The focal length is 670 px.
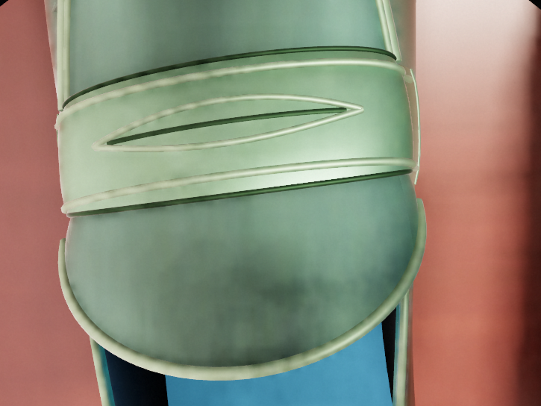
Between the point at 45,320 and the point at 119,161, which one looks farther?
the point at 45,320

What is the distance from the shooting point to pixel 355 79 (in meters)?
0.136

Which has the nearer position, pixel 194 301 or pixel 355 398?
pixel 194 301

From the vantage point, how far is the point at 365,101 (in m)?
0.135

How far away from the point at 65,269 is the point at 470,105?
0.125 metres

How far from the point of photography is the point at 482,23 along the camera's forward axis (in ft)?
0.626

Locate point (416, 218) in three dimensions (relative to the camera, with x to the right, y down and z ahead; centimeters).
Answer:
(3.0, 0.3, 13.7)

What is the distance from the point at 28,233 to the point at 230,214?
0.116 metres

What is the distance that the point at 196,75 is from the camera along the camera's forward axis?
13.7 cm

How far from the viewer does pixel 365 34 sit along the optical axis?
0.459 ft

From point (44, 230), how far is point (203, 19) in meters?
0.112

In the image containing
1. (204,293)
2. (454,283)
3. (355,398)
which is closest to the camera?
(204,293)

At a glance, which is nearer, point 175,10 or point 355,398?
point 175,10

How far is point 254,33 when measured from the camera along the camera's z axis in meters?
0.139

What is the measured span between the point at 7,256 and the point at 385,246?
147 millimetres

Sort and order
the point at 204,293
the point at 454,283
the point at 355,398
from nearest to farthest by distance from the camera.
the point at 204,293 → the point at 355,398 → the point at 454,283

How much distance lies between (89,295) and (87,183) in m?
0.024

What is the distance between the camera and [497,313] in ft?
0.713

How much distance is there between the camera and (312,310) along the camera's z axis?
4.94 inches

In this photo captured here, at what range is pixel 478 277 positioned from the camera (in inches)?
8.43

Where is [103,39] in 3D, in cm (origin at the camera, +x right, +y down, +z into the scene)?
(-3.7, -3.6, 14.7)

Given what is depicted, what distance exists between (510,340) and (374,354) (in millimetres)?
59

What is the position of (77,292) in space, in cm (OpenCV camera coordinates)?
(-4.1, 1.9, 14.0)
